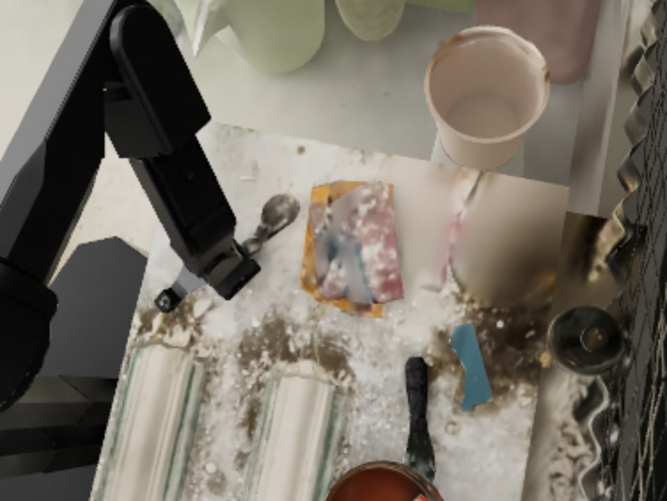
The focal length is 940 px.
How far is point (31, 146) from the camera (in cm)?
97.4
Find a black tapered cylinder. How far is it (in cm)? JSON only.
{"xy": [417, 416], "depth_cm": 130.6}
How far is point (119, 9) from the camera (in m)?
1.044
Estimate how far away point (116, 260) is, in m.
2.039
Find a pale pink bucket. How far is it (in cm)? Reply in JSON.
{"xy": [494, 98], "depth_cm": 194.1}
